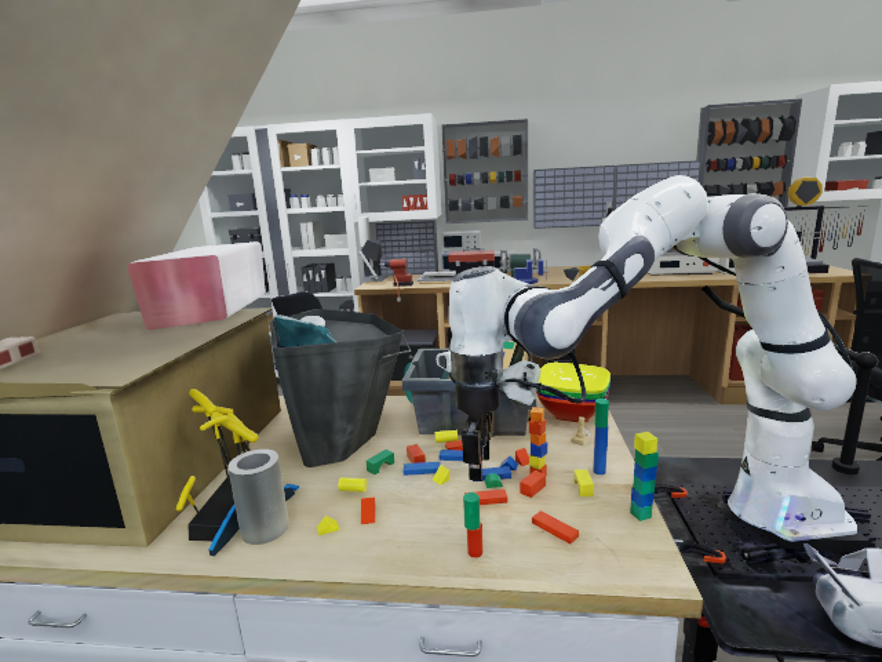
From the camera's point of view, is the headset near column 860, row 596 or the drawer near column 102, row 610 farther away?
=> The drawer.
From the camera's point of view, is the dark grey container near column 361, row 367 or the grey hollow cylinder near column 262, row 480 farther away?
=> The dark grey container.
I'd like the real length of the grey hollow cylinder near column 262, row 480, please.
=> 18.2 cm.
